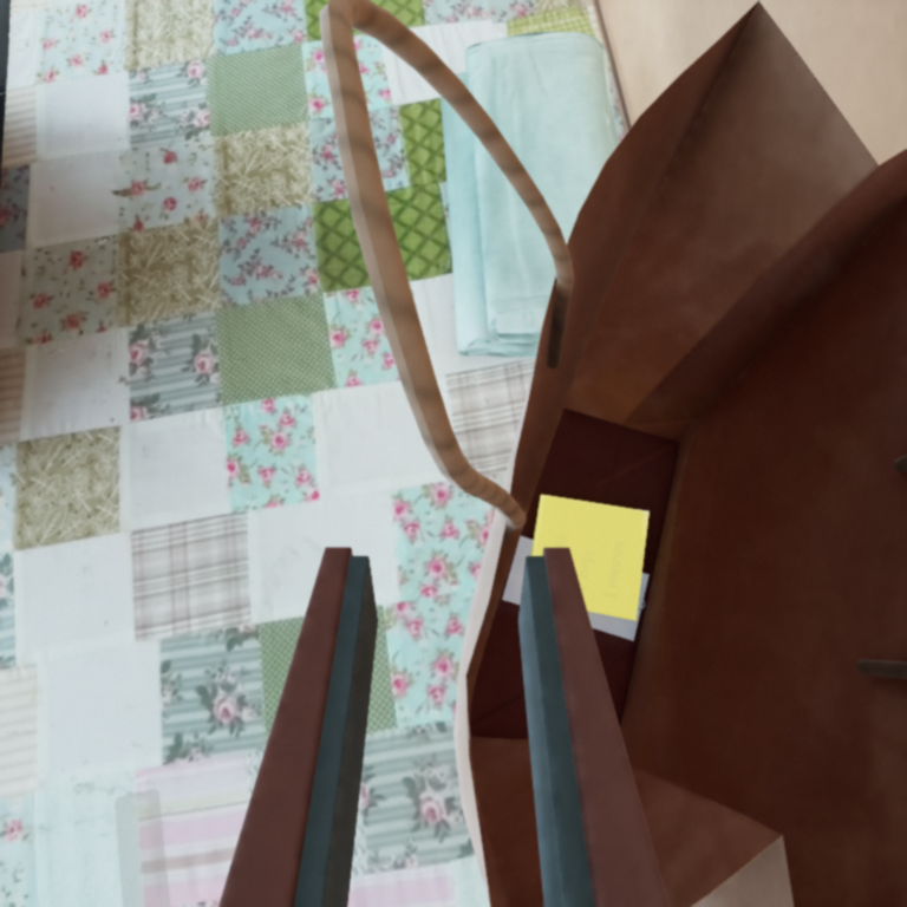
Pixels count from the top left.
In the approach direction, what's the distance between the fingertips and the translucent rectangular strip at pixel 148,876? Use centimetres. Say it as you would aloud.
Six centimetres
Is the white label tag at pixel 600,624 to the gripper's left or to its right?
Right
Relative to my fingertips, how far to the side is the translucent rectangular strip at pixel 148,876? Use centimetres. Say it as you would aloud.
Twenty centimetres left
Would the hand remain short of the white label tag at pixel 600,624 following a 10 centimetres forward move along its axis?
Yes
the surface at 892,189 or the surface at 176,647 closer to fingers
The surface at 892,189
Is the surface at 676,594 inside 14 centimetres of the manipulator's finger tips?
No
